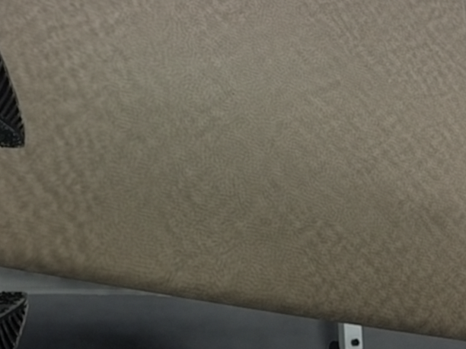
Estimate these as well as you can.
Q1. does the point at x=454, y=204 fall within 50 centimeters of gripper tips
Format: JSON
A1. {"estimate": true}

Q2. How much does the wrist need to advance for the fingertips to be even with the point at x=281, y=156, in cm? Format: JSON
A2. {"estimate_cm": 13.2}

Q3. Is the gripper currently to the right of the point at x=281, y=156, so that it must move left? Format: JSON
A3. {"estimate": false}

